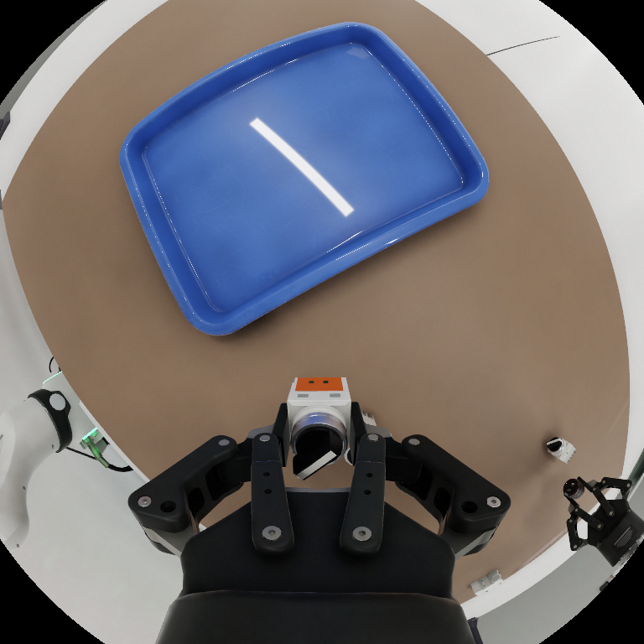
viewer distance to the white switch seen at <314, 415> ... 12.6 centimeters
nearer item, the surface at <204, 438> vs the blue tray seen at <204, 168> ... the blue tray seen at <204, 168>
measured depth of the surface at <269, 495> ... 7.3 centimeters
